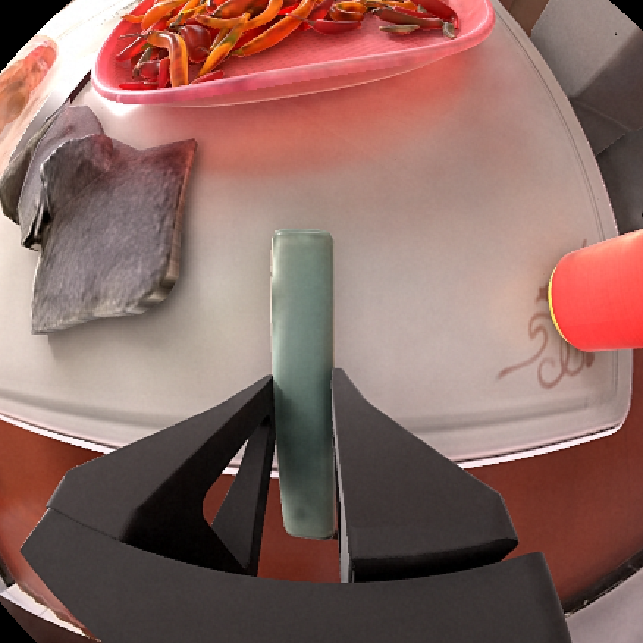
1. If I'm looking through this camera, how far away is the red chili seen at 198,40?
0.148 m.
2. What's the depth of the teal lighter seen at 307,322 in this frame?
0.096 m.
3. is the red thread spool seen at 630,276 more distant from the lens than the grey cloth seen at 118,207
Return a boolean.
False
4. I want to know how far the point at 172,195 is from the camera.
0.155 m.
